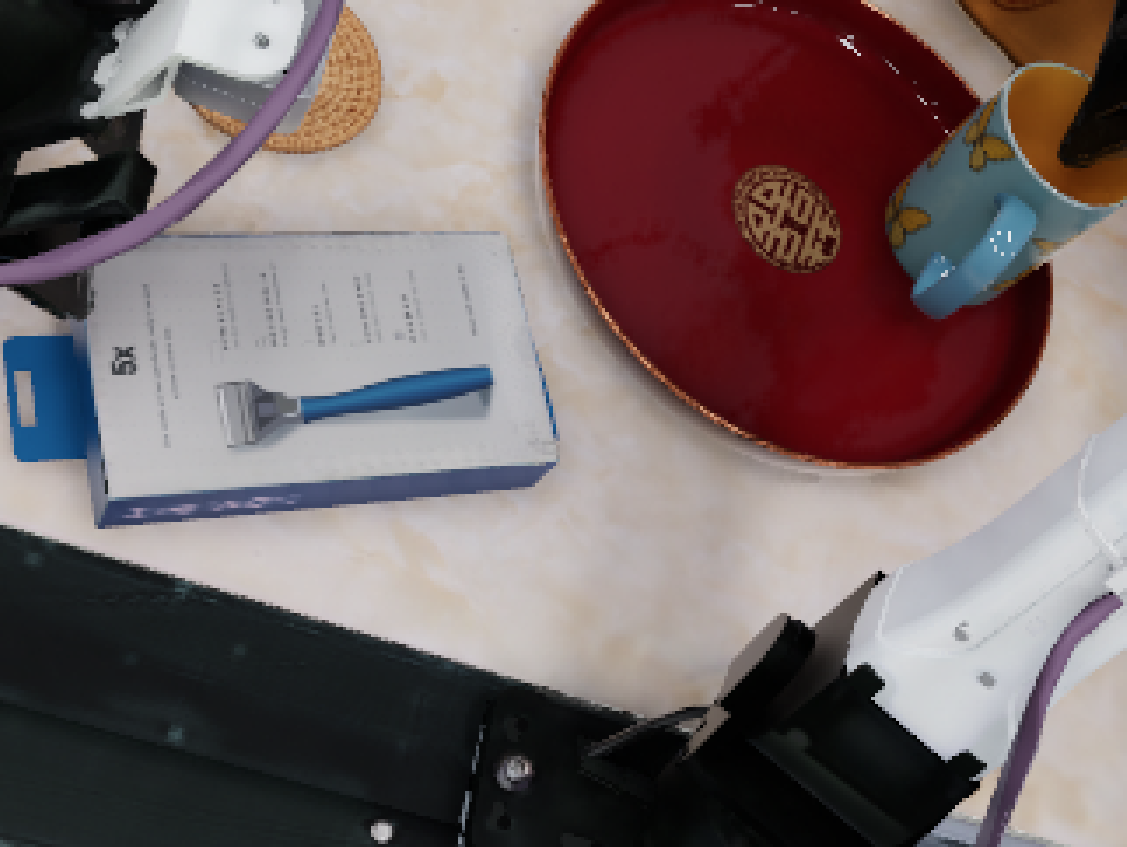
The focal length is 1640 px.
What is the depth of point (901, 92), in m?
0.949
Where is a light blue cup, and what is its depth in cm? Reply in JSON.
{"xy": [936, 222], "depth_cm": 85.4}
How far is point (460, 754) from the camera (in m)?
0.670
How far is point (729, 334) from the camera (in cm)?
81.8
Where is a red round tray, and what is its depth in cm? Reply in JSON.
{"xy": [652, 155], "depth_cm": 84.8}
